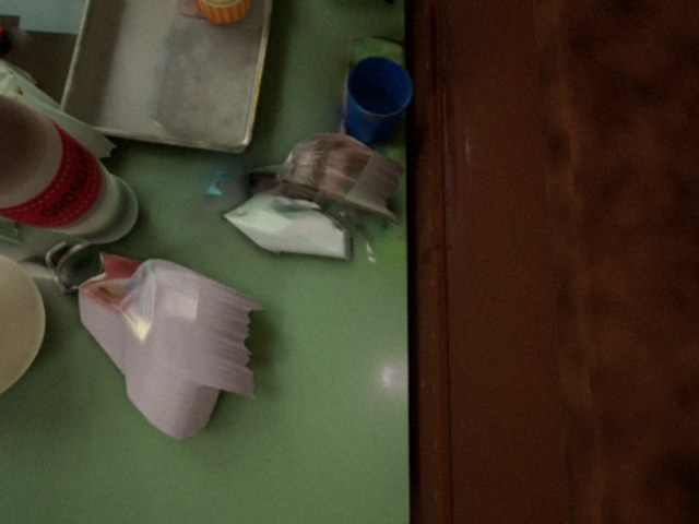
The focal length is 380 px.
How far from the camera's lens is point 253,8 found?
0.55m

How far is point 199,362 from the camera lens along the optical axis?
0.39 meters

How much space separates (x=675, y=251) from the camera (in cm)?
19.4

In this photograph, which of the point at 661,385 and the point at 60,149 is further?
the point at 60,149

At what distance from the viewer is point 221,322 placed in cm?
41.4

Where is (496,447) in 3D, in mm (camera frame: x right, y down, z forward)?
(117, 147, 302)

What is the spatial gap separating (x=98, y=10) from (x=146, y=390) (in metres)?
0.48

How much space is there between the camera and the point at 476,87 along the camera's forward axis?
1.180ft

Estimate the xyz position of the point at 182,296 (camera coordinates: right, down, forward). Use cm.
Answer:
(-17.3, 3.6, 39.6)

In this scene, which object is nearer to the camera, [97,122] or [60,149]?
[60,149]

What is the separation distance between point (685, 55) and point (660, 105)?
1.48 inches

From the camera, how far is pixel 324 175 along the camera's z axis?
44.8 cm

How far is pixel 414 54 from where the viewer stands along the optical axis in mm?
591

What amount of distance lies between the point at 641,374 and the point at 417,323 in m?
0.35

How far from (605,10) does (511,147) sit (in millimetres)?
98

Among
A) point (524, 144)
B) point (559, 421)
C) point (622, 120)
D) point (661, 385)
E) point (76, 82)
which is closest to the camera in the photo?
point (661, 385)

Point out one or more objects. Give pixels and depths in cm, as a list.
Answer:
- pale wrapper [288, 224]: 48.8 cm
- blue cup [381, 81]: 50.5 cm
- soda bottle [43, 169]: 30.3 cm
- lilac bag [203, 324]: 40.3 cm
- crumpled brownish-grey bag [355, 165]: 44.3 cm

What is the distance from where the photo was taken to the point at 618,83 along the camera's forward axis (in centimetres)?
20.6
